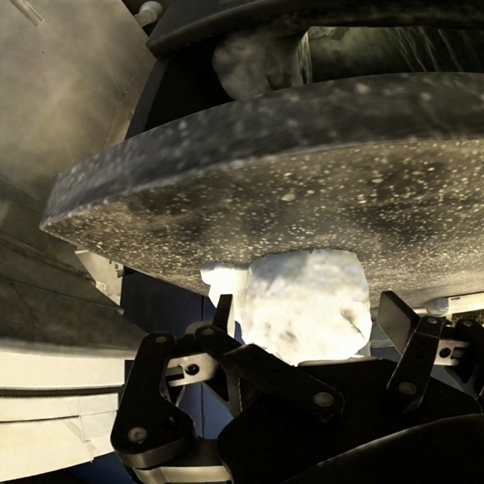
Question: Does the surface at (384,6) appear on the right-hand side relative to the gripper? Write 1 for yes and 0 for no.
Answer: 1

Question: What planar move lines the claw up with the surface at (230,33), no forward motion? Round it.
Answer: 5 cm left and 21 cm up

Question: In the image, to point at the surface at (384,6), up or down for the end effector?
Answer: Up

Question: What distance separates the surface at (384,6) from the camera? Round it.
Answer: Approx. 17 cm

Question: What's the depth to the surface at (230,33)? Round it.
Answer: Approx. 21 cm

